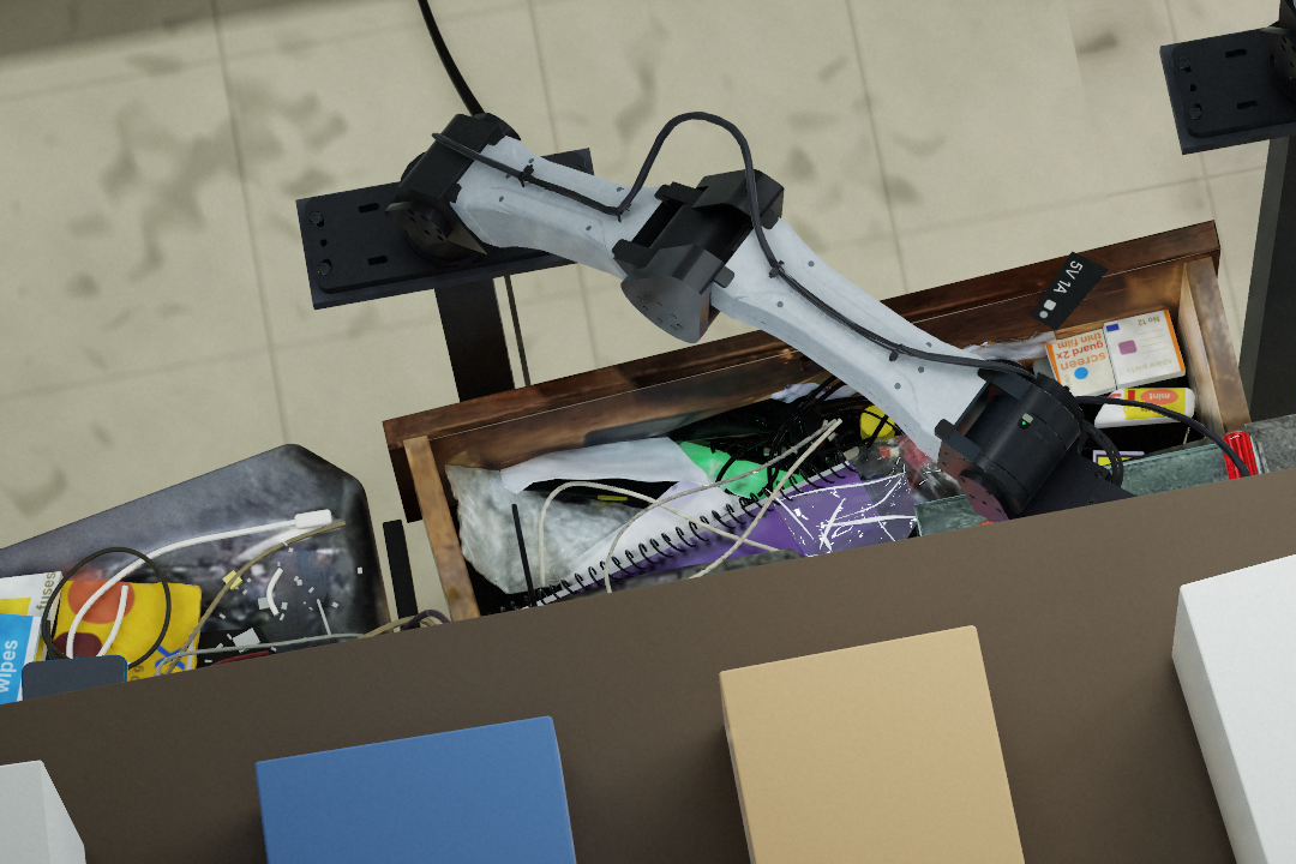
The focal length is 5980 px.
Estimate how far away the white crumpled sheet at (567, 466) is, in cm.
429.8
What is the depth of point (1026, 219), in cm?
506.1
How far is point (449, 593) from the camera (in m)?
4.17
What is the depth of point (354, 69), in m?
5.12
